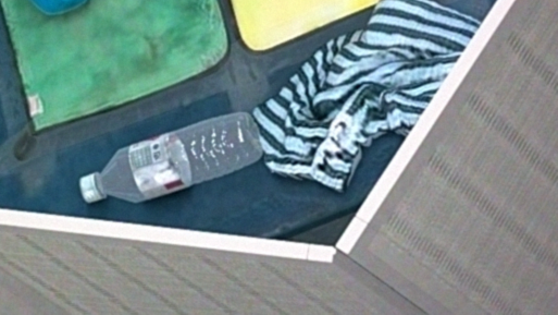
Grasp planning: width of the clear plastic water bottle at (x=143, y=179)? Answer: 0.07 metres
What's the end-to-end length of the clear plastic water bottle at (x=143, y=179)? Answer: 0.21 metres
